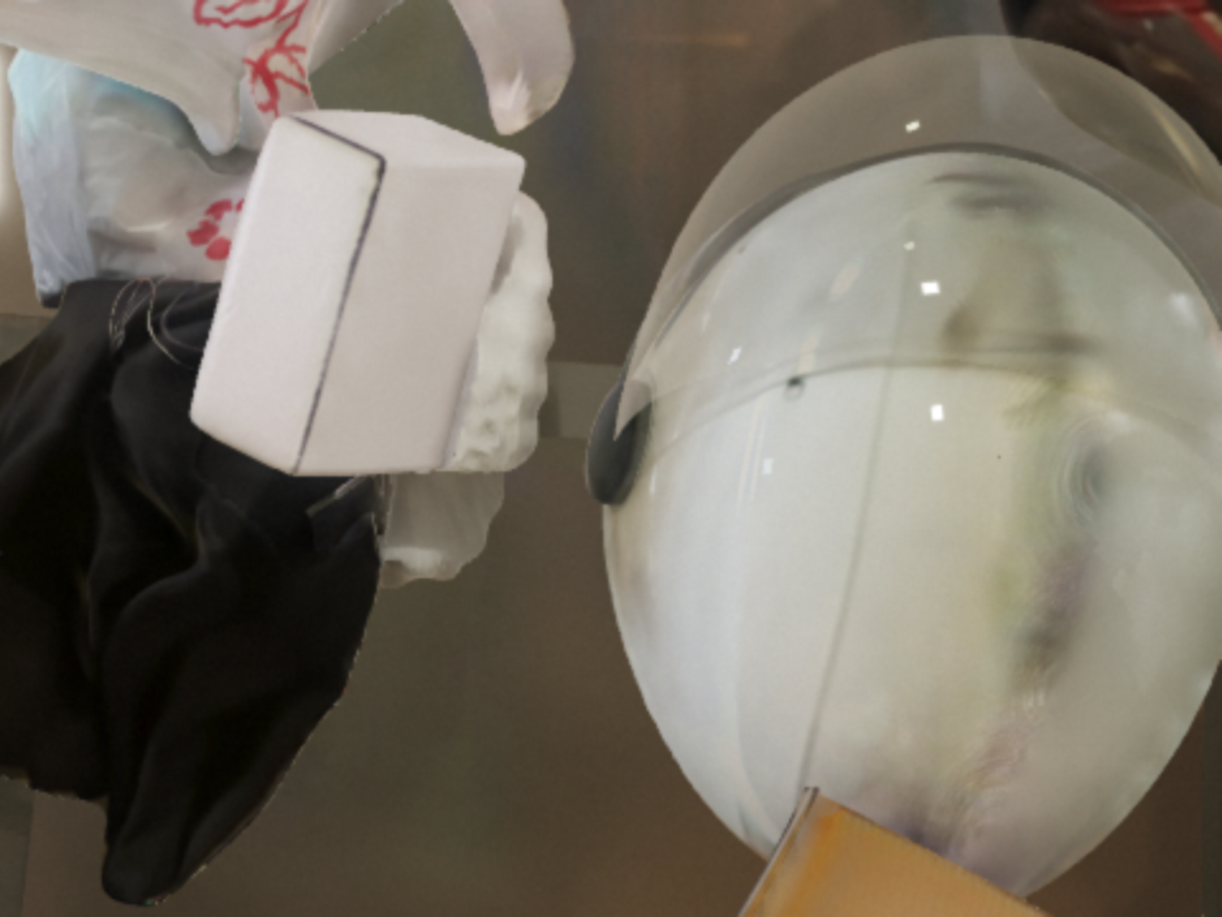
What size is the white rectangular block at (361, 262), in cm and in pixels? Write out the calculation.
True size: about 13.8 cm
Opposite edges: (302, 476), (403, 114)
Apparent size = sqrt((403 - 302)^2 + (476 - 114)^2) = 376 px
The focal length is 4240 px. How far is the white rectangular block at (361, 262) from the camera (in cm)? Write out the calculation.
Distance from the camera = focal length * true size / apparent size = 4240 * 13.8 / 376 = 155.6 cm
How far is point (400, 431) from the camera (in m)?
1.536
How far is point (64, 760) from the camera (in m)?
1.633
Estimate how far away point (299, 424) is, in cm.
150.4
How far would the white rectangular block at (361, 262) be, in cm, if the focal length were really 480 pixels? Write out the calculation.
Distance from the camera = focal length * true size / apparent size = 480 * 13.8 / 376 = 17.6 cm
